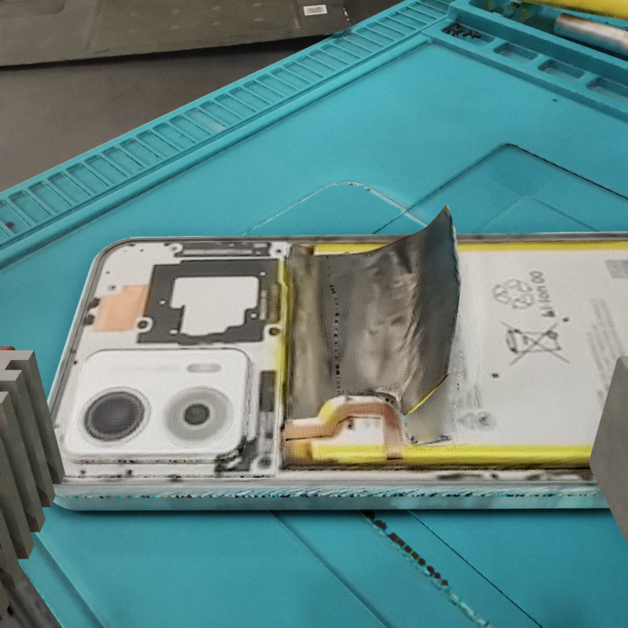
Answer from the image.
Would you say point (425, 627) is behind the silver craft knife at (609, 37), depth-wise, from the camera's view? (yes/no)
no

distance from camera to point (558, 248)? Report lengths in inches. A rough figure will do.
7 inches

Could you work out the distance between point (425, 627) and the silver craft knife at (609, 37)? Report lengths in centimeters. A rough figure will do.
22 centimeters

